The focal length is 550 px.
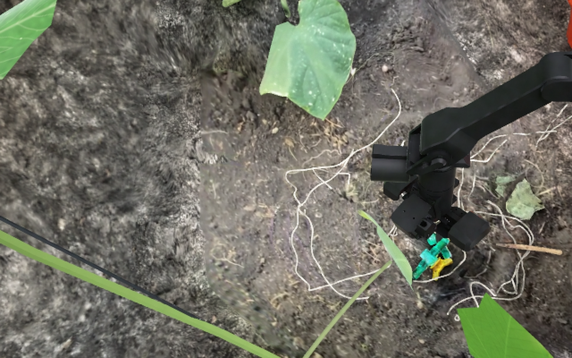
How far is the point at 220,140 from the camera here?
1260 mm

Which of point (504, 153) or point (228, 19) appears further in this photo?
point (228, 19)

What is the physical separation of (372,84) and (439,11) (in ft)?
0.720

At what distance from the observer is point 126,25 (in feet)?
4.218

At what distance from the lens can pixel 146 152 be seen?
4.124ft

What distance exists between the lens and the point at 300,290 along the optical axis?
109.9 centimetres

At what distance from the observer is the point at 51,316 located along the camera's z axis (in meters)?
1.207

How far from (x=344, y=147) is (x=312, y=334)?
419 millimetres

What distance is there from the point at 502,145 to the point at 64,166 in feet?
3.181

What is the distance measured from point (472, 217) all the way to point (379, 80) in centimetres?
49.9

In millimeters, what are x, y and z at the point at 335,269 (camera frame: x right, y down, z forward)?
(100, 183, 1110)

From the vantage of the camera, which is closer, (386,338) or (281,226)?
(386,338)

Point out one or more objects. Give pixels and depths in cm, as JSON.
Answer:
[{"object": "pale green leaf", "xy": [524, 198], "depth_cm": 110.5}, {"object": "light brown stick", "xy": [539, 250], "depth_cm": 102.8}, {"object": "valve", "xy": [438, 262], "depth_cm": 105.6}]

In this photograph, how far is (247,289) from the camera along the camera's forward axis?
1.140m

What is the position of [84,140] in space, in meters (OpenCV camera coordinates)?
(-0.461, -0.089, 1.261)

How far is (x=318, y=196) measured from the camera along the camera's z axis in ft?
3.935

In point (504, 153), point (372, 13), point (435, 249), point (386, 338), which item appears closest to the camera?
point (386, 338)

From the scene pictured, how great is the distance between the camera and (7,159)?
4.184ft
